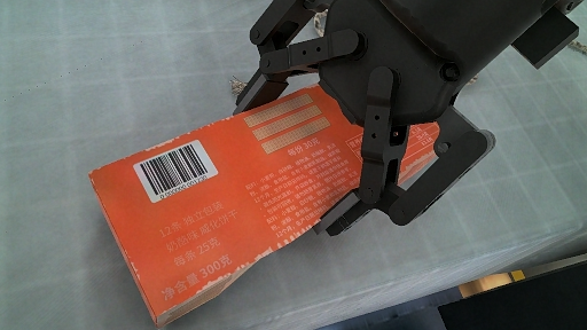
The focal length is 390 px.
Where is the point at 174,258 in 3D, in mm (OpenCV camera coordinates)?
(-59, 46, 191)

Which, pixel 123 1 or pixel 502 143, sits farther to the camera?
pixel 502 143

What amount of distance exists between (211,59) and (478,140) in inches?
9.28

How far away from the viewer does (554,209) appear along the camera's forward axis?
33.8cm

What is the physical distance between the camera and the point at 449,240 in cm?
29.9

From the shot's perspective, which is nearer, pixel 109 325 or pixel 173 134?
pixel 109 325

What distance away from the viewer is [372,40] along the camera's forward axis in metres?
0.192

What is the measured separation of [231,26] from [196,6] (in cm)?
3.8

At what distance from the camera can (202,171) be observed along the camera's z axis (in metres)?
0.218

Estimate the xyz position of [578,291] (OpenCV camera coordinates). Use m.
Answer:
(0.305, 0.135, 0.413)

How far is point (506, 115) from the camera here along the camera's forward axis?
382mm

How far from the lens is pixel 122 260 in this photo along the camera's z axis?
0.781 ft

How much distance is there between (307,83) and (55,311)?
0.811 feet

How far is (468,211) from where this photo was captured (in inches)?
12.44

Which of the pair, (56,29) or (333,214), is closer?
(333,214)

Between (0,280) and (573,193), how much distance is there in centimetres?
44.5

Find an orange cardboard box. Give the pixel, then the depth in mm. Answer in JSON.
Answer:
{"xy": [190, 219], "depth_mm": 203}

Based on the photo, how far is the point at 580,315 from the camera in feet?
1.361
